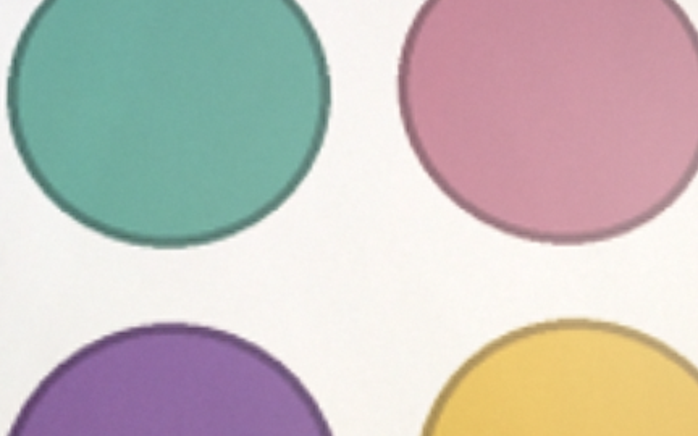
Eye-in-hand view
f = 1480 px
measured depth of the point at (x=233, y=92): 10.5 cm
the point at (x=160, y=99) camera range: 10.4 cm
the point at (x=83, y=120) range from camera: 10.3 cm
depth reading for the point at (x=328, y=377): 10.0 cm
camera-to-point at (x=561, y=307) distance: 10.2 cm
the point at (x=438, y=289) depth value: 10.2 cm
